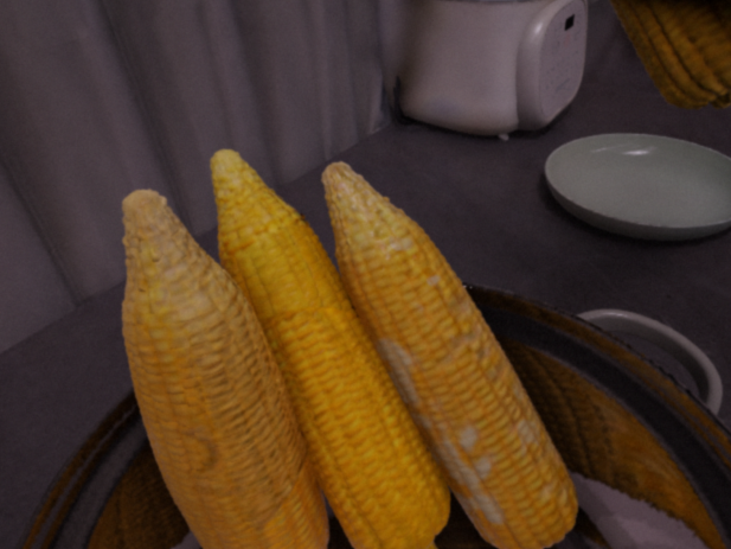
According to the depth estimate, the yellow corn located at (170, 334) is 15.8 cm from the camera.
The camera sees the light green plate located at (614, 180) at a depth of 57.9 cm.
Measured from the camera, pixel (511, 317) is 24.6 cm away.
